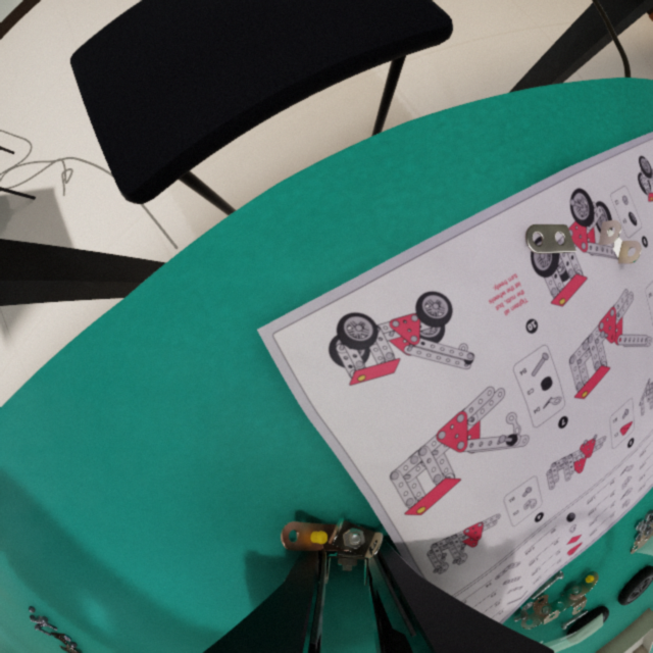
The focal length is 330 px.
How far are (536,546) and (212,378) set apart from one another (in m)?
0.145

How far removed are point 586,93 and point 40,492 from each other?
0.307 meters

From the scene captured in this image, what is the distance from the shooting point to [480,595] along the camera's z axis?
90 millimetres

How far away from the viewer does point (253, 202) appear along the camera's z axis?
3.48 inches

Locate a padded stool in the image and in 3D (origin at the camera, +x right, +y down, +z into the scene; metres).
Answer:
[173, 72], at (-0.212, -0.352, 0.323)

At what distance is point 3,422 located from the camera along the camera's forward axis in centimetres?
9.9

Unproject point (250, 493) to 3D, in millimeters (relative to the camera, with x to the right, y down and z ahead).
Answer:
(-25, 56, 98)

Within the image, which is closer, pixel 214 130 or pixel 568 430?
pixel 568 430

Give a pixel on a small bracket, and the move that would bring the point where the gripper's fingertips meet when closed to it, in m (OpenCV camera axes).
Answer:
[605, 233], offset (0.088, -0.115, -0.019)

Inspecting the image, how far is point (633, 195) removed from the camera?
0.272ft

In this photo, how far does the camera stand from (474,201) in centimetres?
8.7

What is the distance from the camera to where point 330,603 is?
0.104m

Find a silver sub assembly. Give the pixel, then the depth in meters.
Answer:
(543, 615), 0.095 meters

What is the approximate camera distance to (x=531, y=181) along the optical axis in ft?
0.282

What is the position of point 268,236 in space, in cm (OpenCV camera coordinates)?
(-1.6, -2.6, 8.9)

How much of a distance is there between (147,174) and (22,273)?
0.712 feet

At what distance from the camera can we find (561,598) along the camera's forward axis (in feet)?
0.330

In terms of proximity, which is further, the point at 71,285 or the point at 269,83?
the point at 269,83

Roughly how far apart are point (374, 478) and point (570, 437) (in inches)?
2.99

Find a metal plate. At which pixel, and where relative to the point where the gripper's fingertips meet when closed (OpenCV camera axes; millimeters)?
(546, 245), offset (62, -109, -14)

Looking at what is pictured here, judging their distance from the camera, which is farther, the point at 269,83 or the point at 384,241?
the point at 269,83

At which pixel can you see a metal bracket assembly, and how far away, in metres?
(352, 540), 0.089 metres
